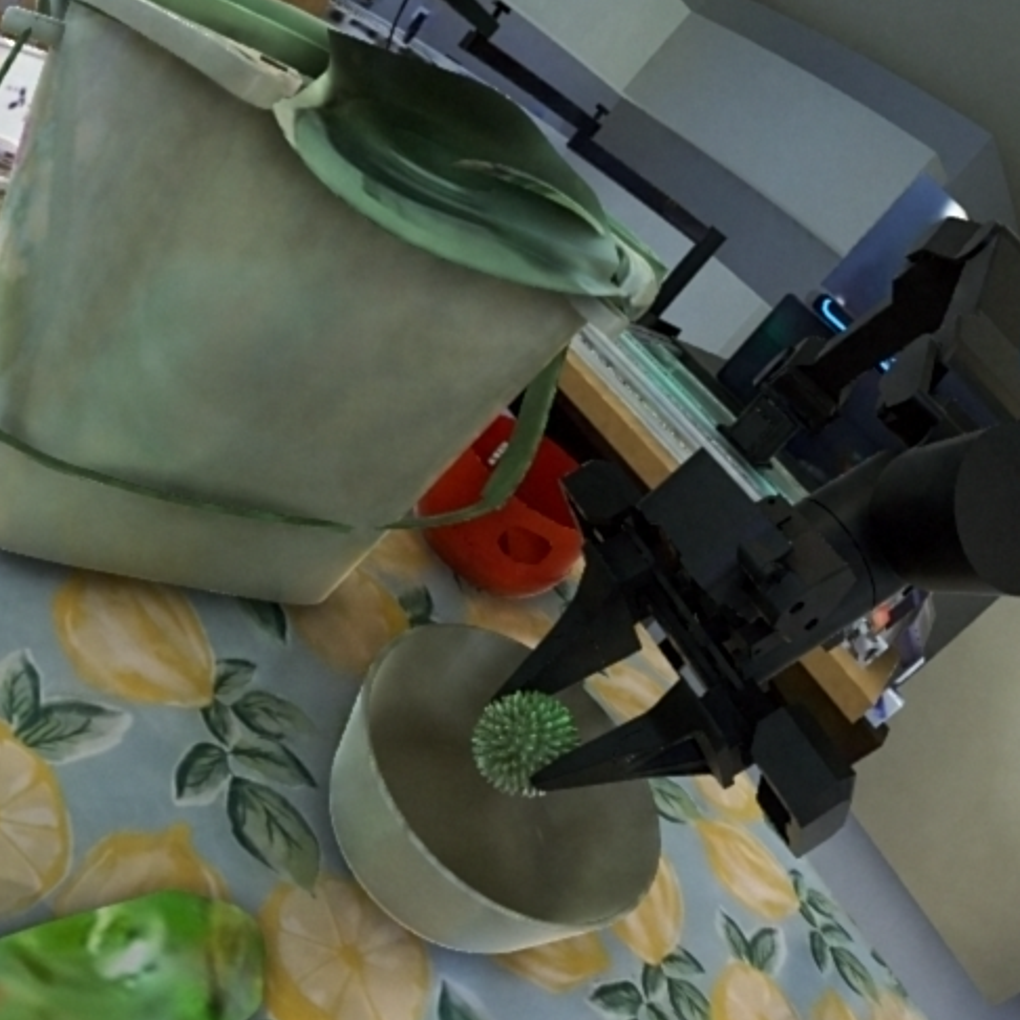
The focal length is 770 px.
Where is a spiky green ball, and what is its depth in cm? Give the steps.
Position in the image: (515, 746)
Edge pixels: (494, 780), (551, 698)
Apparent size = sqrt((551 - 494)**2 + (780 - 698)**2) = 100 px
Physical size ~ 4.1 cm
Distance = focal length * physical size / apparent size = 770 * 4.1 / 100 = 31.6 cm
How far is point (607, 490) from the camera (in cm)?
32.7
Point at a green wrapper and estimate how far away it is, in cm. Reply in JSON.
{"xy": [181, 968], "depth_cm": 19.8}
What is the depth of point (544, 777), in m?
0.285
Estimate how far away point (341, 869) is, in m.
0.277
